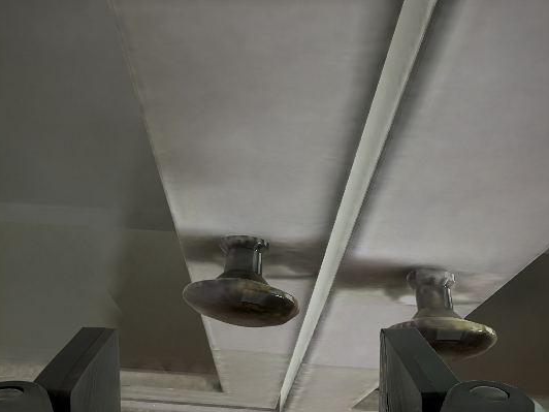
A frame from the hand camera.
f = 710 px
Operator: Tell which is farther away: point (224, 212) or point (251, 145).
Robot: point (224, 212)
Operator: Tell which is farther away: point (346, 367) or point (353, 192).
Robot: point (346, 367)
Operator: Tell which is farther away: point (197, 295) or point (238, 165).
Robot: point (197, 295)
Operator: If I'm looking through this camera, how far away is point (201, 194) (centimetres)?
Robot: about 18.5 cm
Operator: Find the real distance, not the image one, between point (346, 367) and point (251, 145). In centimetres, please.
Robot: about 25.8 cm
